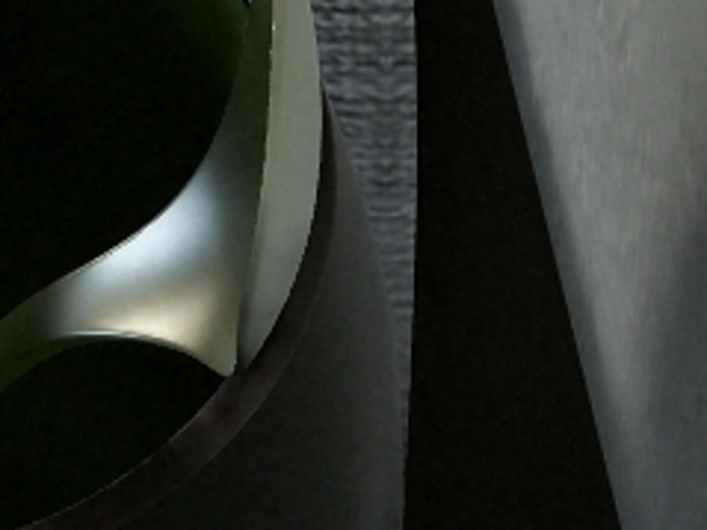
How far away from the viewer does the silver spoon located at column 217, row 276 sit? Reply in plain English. As far as I can tell, the silver spoon located at column 217, row 276 is 41.3 cm from the camera.
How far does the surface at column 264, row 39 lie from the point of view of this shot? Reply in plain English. As far as I can tell, the surface at column 264, row 39 is 40.4 cm from the camera.
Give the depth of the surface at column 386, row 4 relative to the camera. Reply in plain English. As far as I can tell, the surface at column 386, row 4 is 56.6 cm from the camera.
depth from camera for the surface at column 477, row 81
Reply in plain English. From the lens, the surface at column 477, row 81 is about 56.6 cm away.
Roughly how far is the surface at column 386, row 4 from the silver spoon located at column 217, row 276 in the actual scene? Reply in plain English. A straight line from the surface at column 386, row 4 to the silver spoon located at column 217, row 276 would be 15.7 cm long.
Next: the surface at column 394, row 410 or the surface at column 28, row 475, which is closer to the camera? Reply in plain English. Of the surface at column 394, row 410 and the surface at column 28, row 475, the lower depth value goes to the surface at column 394, row 410.
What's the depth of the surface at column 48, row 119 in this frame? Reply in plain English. Measured from the camera, the surface at column 48, row 119 is 49.1 cm away.
